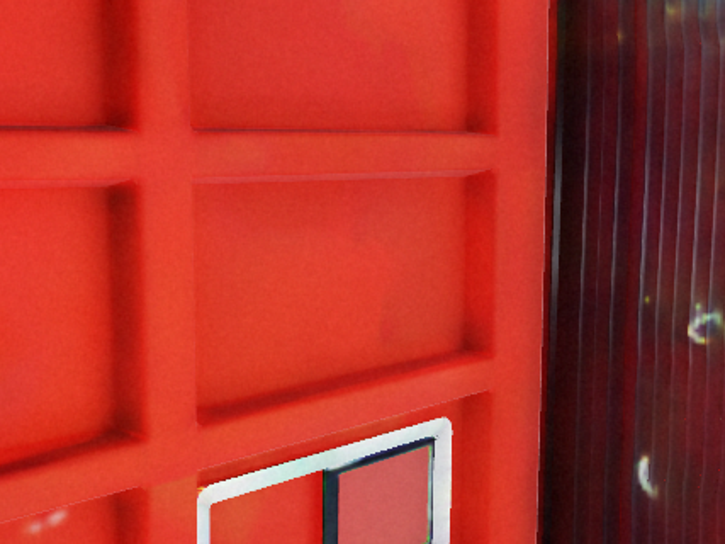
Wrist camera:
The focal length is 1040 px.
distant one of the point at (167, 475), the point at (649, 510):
point at (649, 510)
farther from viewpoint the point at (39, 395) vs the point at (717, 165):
point at (717, 165)
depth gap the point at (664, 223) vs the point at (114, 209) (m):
0.15
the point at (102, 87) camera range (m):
0.29
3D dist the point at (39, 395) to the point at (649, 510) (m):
0.28
